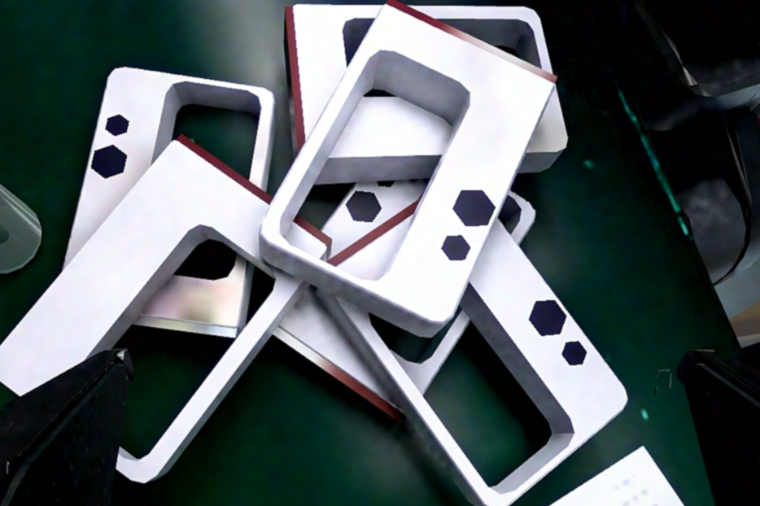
fingertips to the small clear bottle located at (6,229) - 18 cm.
L/R offset from the gripper to point (638,235) - Right: 12 cm.
distance from fingertips to point (592,342) - 19 cm.
